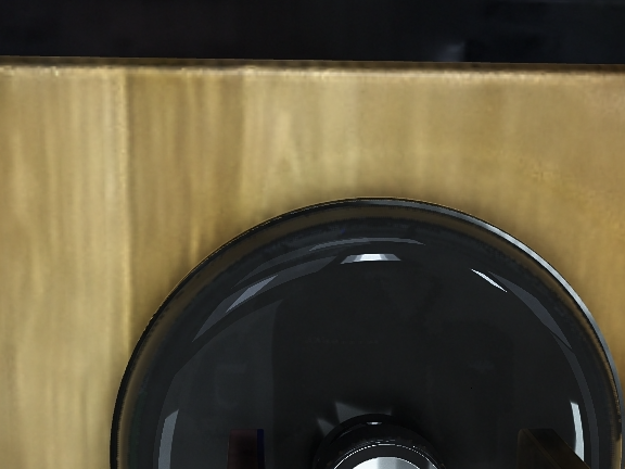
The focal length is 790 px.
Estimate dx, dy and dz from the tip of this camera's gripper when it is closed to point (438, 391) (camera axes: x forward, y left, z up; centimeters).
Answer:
(1.0, -1.2, 1.4)

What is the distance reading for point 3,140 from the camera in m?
0.178

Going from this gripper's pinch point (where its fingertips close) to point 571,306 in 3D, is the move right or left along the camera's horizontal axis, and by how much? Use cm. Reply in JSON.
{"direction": "right", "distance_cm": 4.3}

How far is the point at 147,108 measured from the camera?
0.179 meters

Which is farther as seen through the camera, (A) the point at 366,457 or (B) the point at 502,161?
(B) the point at 502,161

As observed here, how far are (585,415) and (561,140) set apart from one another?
0.208 feet

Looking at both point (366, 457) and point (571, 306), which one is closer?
point (366, 457)

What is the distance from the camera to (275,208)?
0.608 ft

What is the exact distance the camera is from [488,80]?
185mm

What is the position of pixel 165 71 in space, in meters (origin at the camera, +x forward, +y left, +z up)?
(0.179, 0.033, 0.037)

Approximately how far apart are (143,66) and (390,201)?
0.210ft

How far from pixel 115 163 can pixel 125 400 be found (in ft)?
0.180

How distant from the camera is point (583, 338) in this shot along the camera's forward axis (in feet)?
0.601

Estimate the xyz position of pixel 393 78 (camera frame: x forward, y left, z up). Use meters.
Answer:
(0.183, -0.019, 0.036)

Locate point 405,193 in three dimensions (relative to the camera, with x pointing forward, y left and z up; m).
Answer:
(0.187, -0.022, 0.010)

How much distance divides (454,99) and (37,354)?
115 mm

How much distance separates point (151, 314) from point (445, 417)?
2.83 inches

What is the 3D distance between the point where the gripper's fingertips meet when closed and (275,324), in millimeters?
38

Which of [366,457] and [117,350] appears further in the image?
[117,350]

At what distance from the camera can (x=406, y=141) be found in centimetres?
18.5

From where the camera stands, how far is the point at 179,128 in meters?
0.181

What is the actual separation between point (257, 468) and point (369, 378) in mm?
42

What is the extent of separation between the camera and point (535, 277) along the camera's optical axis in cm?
18.1

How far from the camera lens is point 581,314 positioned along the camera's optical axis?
0.613ft
